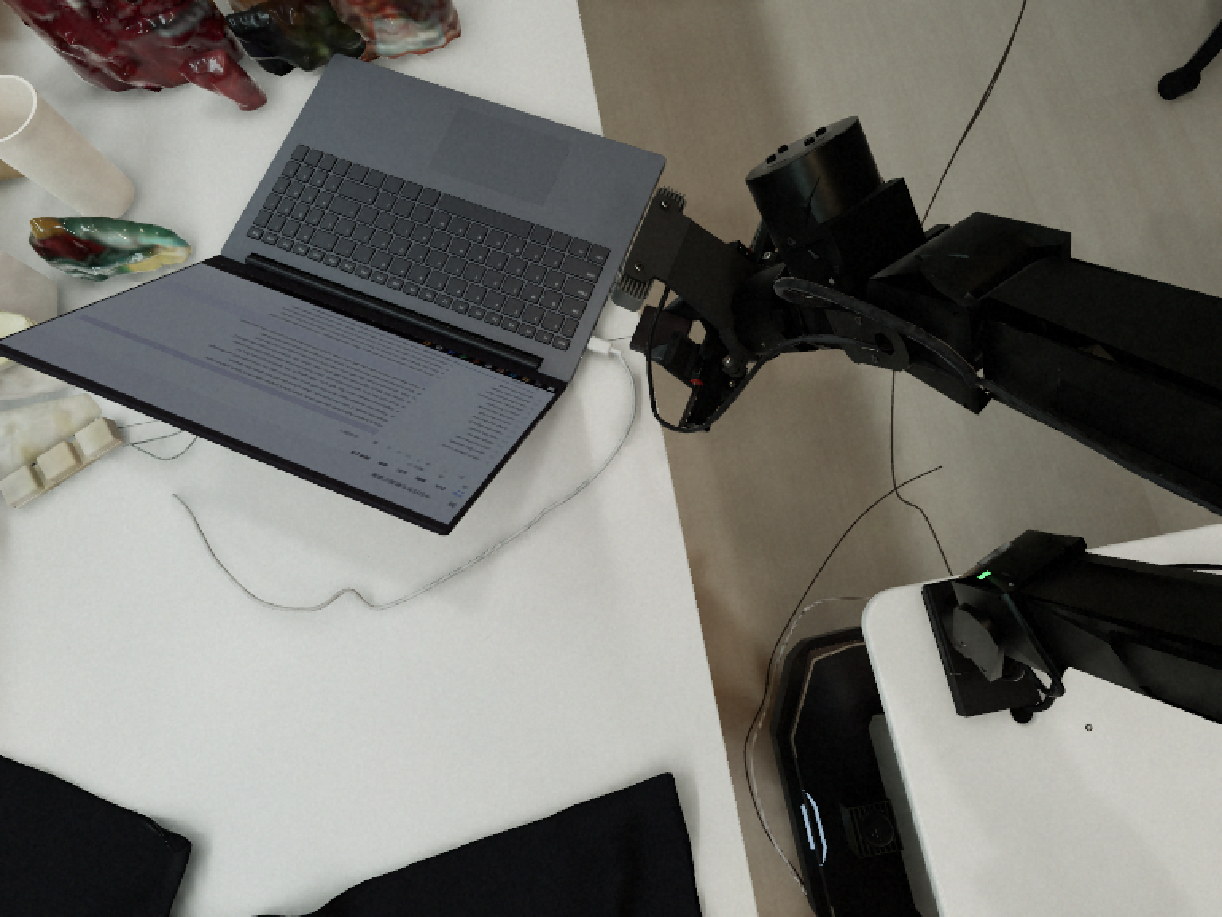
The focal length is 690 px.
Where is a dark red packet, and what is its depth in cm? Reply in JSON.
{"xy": [226, 83], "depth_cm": 63.7}
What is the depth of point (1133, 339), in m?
0.24
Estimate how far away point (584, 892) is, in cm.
49.6
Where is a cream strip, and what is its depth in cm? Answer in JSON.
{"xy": [40, 481], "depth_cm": 58.9}
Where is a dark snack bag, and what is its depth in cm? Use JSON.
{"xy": [296, 34], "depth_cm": 64.8}
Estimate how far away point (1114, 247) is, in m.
1.41
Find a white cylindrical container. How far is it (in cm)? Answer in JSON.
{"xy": [40, 147], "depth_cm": 56.4}
